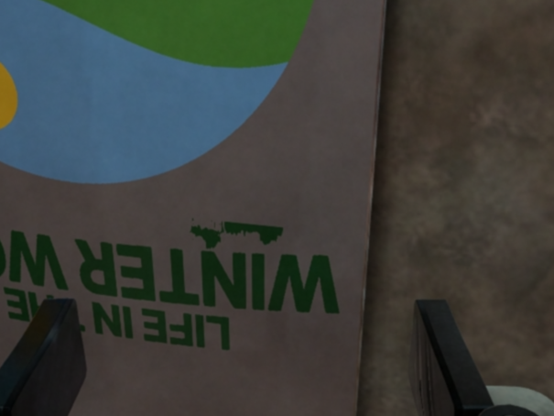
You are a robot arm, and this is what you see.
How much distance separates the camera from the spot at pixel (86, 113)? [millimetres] About 166 millimeters
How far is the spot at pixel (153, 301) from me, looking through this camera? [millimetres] About 184 millimeters
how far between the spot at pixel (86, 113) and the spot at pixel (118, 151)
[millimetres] About 12 millimeters
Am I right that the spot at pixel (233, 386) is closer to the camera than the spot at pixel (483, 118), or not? No
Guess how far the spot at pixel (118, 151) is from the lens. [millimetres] About 168 millimeters
